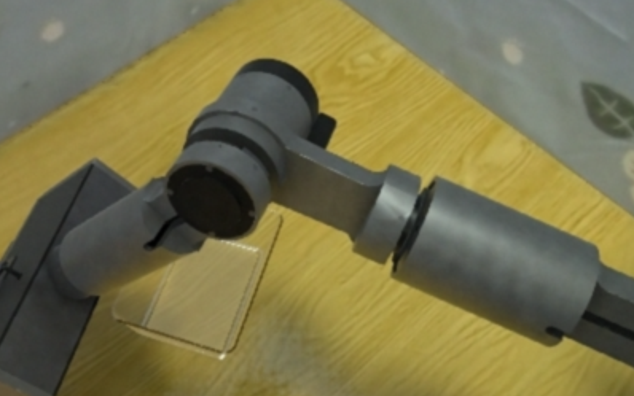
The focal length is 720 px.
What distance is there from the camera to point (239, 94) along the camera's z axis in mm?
375

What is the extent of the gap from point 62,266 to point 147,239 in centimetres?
7.5

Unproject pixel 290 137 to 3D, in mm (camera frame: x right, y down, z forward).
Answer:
(-13, -31, 368)

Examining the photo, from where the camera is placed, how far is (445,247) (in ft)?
1.148

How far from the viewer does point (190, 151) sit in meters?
0.344

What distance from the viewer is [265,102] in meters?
0.372

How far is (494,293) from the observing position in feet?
1.157

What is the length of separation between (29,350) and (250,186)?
168 millimetres

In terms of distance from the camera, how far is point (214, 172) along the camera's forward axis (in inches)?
13.25

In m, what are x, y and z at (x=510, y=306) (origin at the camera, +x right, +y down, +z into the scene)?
(0.096, 0.054, 0.354)

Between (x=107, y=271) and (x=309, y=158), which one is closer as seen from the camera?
(x=309, y=158)

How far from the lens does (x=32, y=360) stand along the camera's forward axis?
396 millimetres

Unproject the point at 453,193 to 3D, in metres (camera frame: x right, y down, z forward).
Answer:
(0.068, -0.002, 0.361)

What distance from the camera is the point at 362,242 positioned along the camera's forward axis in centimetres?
36.2

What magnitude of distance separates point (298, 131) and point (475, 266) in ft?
0.382

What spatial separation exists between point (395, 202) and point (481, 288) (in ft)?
0.197

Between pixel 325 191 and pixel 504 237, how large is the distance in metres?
0.093

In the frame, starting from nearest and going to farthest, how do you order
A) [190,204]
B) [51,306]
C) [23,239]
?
[190,204] < [51,306] < [23,239]

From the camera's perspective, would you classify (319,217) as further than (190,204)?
Yes

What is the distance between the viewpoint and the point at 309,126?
401 millimetres

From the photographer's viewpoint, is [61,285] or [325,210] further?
[61,285]

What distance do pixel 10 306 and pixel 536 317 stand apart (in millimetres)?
289

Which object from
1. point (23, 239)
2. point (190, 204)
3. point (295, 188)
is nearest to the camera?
point (190, 204)
